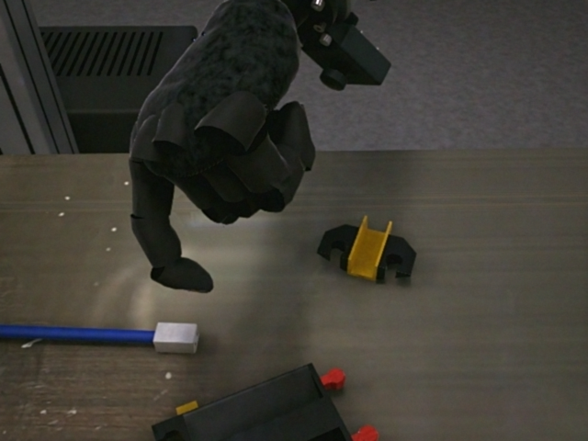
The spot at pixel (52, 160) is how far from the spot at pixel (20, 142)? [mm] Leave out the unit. 152
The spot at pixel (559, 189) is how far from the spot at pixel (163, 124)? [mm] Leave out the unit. 507
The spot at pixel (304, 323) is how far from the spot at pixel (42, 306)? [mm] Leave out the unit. 237
